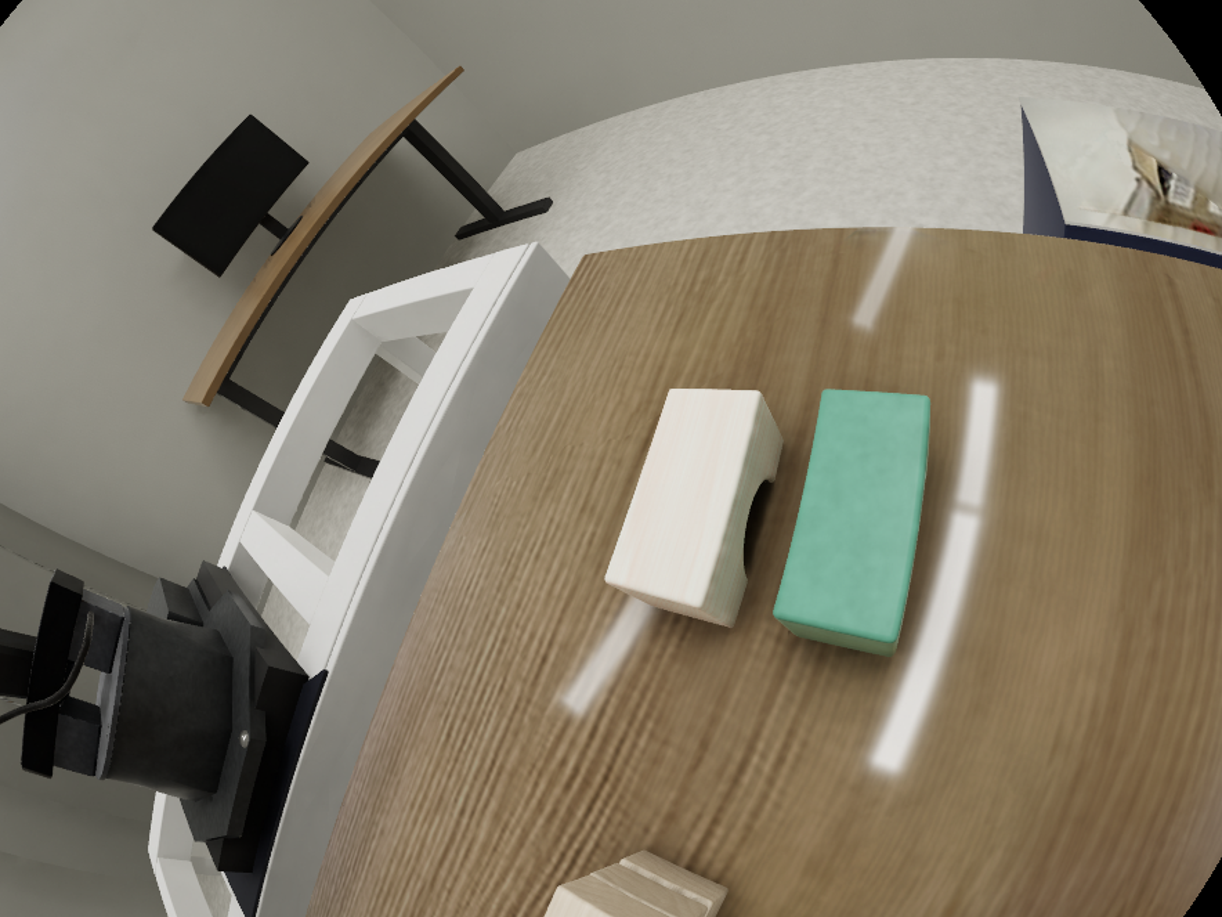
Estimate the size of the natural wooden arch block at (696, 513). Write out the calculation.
Actual size ≈ 6.1 cm
Edge pixels: (667, 609), (734, 390)
Size in the image = √((734 − 667)² + (609 − 390)²) = 229 px
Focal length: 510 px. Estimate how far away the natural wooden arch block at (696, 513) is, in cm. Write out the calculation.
Distance = focal length × actual size ÷ size in the image = 510 × 6.1 ÷ 229 = 13.6 cm
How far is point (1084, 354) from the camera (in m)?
0.097
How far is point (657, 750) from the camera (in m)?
0.131
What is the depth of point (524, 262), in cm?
27.0
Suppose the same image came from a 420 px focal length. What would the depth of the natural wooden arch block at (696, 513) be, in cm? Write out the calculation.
Distance = focal length × actual size ÷ size in the image = 420 × 6.1 ÷ 229 = 11.2 cm
